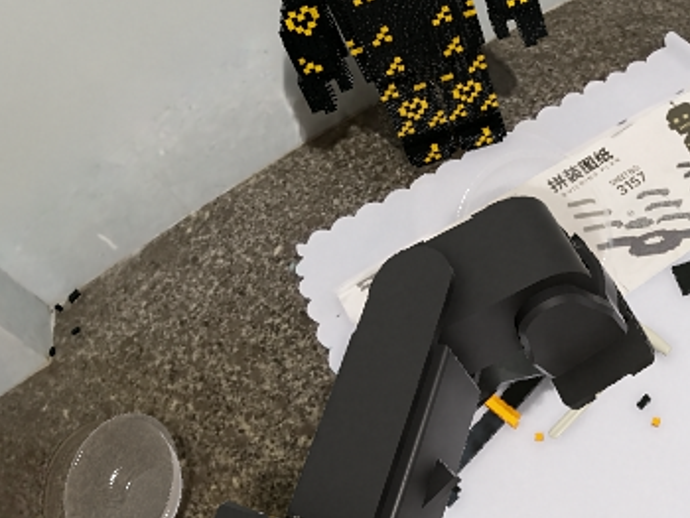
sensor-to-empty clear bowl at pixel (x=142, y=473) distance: 0.658m.
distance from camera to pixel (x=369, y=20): 0.596m.
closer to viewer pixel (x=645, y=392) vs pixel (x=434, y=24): Pixel (x=645, y=392).
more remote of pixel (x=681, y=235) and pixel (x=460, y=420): Pixel (x=681, y=235).
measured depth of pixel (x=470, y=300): 0.311m.
